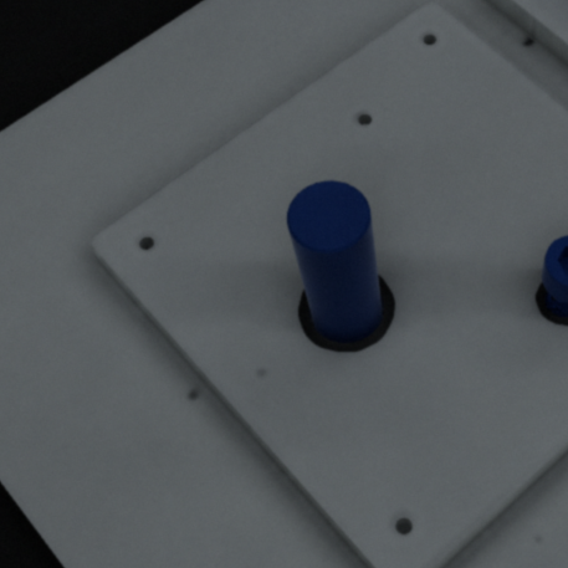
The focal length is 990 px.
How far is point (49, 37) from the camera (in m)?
0.278
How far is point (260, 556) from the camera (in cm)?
20.8
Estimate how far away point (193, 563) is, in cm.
20.8
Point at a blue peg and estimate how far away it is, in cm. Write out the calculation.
Pixel: (336, 238)
Edges: (299, 271), (375, 252)
Size in pixels = sqrt((375 - 299)^2 + (271 - 252)^2) = 78 px
Physical size ≈ 1.5 cm
Distance from the camera = focal length * physical size / size in pixels = 990 * 1.5 / 78 = 19.0 cm
